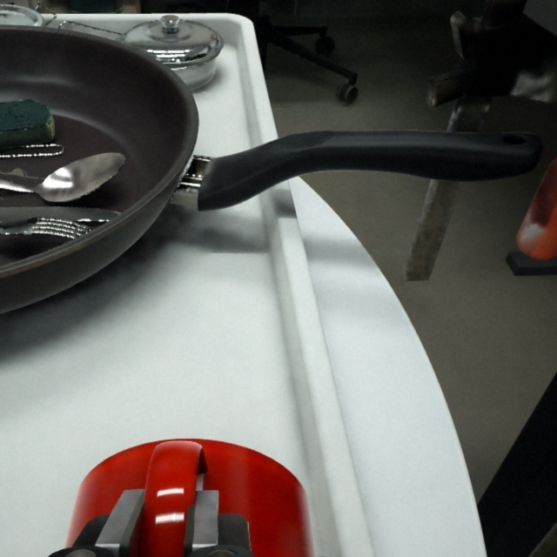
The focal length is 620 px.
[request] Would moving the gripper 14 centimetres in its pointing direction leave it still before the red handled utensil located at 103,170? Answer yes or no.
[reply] yes
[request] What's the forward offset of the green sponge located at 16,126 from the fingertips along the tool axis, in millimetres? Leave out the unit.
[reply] 291
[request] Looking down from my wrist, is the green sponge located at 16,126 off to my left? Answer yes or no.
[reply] yes
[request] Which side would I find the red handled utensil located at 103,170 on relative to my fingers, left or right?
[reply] left
